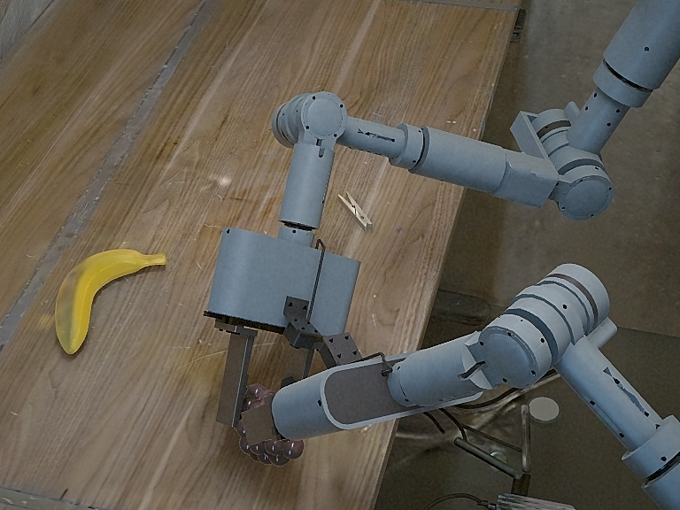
Report the depth value at the wooden clothespin at [368, 225]. (in m)
1.45 metres
Measured from the camera, is the yellow toy banana at [66, 303] farther than the spot at [414, 79]? Answer yes or no.
no
Depth estimate for the spot at [532, 9], please. (in m)
2.07 metres
Find the distance between the spot at [570, 492] and the camera. (in m)
2.20 metres
How much greater is the camera distance to the spot at [163, 170] than to the spot at [74, 488] (m)?
0.38 metres
Depth to the spot at [673, 56], please. (in m)
1.26 metres
Let me know the depth of the spot at [59, 473]. (in m)
1.19 metres
